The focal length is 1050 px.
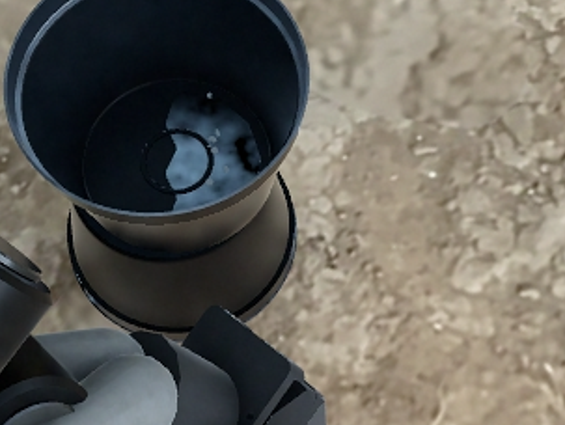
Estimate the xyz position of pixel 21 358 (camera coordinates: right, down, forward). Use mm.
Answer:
(-101, 56, 405)

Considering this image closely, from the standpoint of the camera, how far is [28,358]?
1.335 feet

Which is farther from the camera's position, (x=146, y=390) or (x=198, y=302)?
(x=198, y=302)

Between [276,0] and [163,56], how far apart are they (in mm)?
99

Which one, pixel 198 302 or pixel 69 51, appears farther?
pixel 198 302

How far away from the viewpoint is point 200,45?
1.927 feet

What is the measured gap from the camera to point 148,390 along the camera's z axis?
1.410 feet

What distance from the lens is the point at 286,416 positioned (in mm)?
488

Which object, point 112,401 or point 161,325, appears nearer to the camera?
point 112,401

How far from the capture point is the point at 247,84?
594 mm

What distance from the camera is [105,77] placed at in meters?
0.590

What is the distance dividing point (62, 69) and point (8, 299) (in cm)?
22.2

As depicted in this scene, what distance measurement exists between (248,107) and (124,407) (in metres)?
0.235

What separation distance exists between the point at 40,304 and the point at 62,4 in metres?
0.215

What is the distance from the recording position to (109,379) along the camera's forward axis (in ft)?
1.398

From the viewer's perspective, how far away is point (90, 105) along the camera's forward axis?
59.2cm

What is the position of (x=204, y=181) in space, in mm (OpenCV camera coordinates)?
(-43, -17, 584)
